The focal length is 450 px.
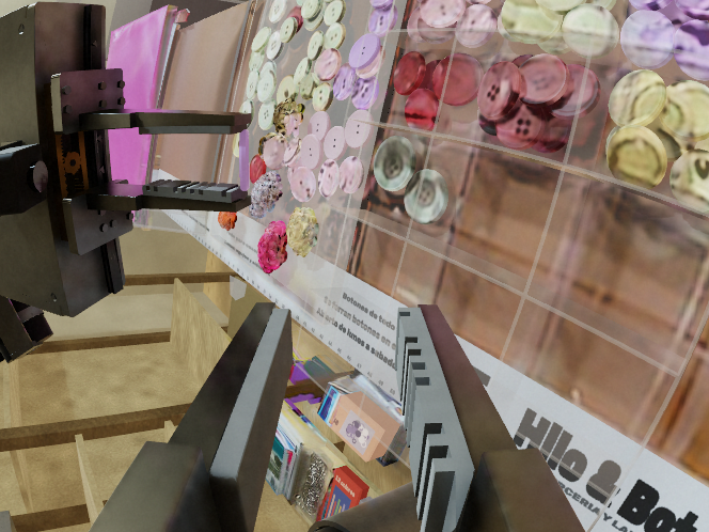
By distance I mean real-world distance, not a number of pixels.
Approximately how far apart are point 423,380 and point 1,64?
0.216 metres

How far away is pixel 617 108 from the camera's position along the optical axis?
142 millimetres

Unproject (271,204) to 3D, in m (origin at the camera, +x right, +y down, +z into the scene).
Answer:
(-0.060, -0.045, 0.323)

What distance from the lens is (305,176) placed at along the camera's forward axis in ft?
0.962

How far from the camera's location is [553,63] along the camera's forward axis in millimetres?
160

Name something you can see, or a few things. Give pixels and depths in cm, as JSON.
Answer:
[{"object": "pale yellow button", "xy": [687, 112], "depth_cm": 12.1}]

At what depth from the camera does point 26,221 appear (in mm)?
172

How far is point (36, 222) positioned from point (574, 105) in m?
0.233

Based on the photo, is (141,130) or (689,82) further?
(141,130)

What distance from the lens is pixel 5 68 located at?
14.5 centimetres

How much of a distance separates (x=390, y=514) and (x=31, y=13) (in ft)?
1.752

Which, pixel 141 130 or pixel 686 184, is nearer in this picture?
pixel 686 184

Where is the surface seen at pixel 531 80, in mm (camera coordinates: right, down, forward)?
(73, -78, 167)

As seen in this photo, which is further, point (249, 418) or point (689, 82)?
point (689, 82)

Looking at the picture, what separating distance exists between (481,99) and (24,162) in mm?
189

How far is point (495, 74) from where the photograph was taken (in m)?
0.180

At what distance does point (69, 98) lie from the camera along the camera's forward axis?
0.492 feet

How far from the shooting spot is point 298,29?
0.308 metres
